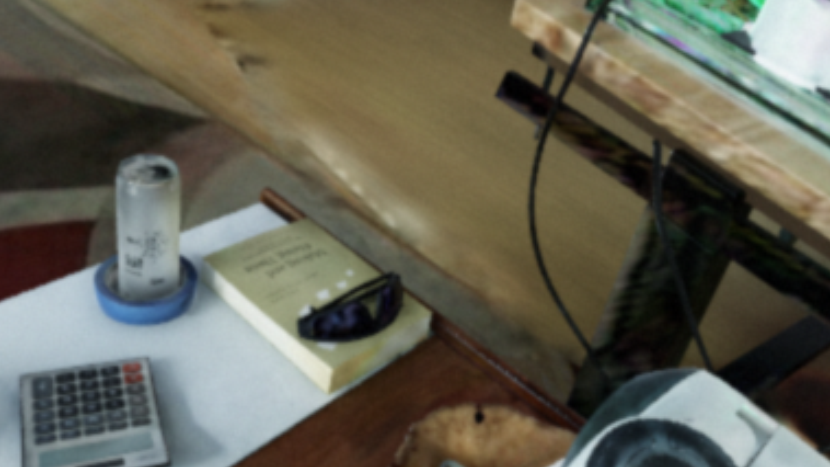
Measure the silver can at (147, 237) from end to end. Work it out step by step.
Actual size ≈ 14.6 cm
Opposite edges: (147, 154), (147, 300)
Size in pixels = 300 − 154 = 146 px
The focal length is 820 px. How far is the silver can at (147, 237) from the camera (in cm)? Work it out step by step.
Distance = focal length × actual size / size in pixels = 820 × 14.6 / 146 = 82.0 cm
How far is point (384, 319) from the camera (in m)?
0.836
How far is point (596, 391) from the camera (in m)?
1.028
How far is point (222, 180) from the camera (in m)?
1.697
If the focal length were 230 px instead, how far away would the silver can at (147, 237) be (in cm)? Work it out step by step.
Distance = focal length × actual size / size in pixels = 230 × 14.6 / 146 = 23.0 cm
